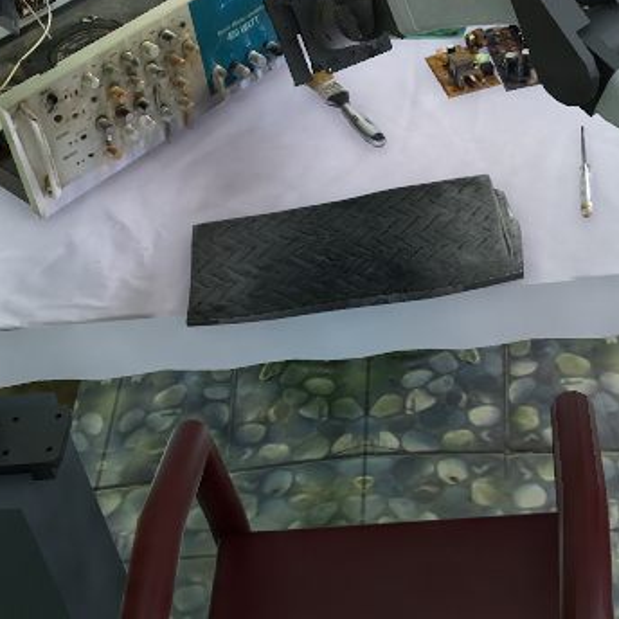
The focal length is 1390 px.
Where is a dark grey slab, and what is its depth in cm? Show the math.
Position in the image: (441, 245)
Opposite edges: (191, 278), (519, 226)
Span in the image = sqrt((519 - 191)**2 + (278 - 226)**2) = 332 px
Physical span ~ 32.5 cm
Depth = focal length * physical span / span in the image = 1390 * 32.5 / 332 = 136.1 cm
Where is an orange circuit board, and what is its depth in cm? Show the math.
Position in the image: (457, 62)
Opposite edges: (435, 75), (489, 61)
Span in the image = sqrt((489 - 435)**2 + (75 - 61)**2) = 56 px
Physical span ~ 6.3 cm
Depth = focal length * physical span / span in the image = 1390 * 6.3 / 56 = 156.4 cm
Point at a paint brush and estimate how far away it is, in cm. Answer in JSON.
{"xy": [340, 101], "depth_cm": 156.5}
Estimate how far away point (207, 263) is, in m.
1.375
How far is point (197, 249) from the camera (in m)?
1.394
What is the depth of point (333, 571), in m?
1.337
